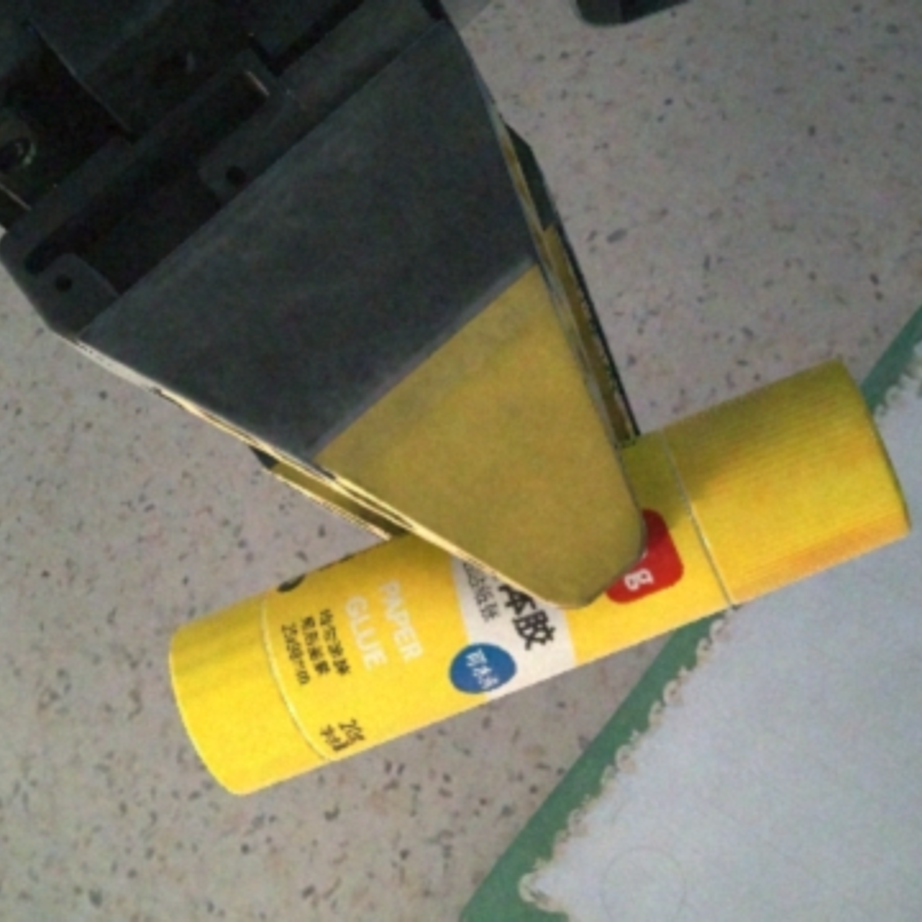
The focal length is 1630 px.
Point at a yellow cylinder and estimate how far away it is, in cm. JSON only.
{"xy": [805, 498], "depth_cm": 20.0}
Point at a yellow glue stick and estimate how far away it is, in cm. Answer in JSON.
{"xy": [326, 687], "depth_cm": 21.0}
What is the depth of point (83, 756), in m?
0.389
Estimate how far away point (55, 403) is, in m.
0.446
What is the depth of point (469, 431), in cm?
18.9
